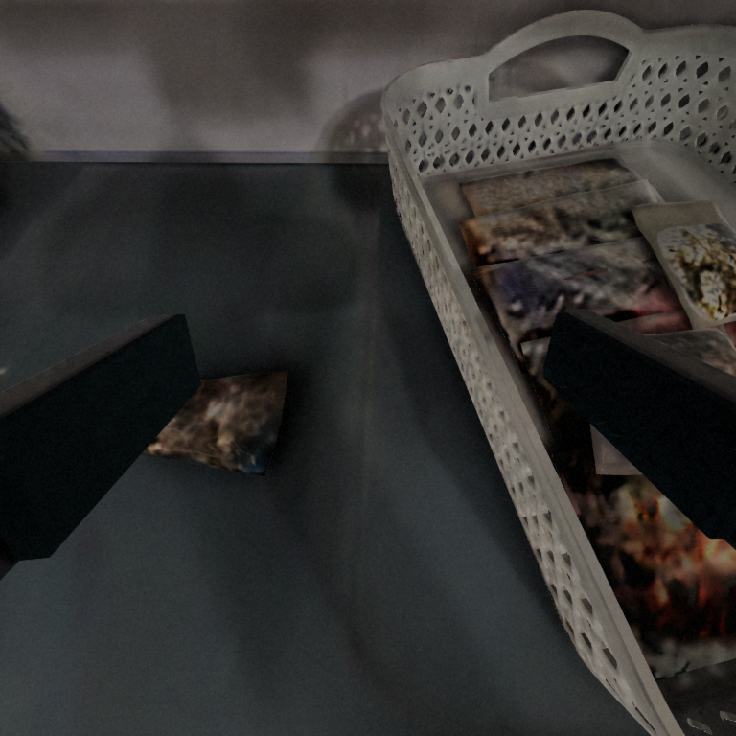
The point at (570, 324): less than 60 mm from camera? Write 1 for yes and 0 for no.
0
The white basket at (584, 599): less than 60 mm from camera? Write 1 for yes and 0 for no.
0
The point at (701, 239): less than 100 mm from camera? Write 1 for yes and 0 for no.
0
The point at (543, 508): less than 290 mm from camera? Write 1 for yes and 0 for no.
1
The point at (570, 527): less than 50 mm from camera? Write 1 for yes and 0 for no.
0
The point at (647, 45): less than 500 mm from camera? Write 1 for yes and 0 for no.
1
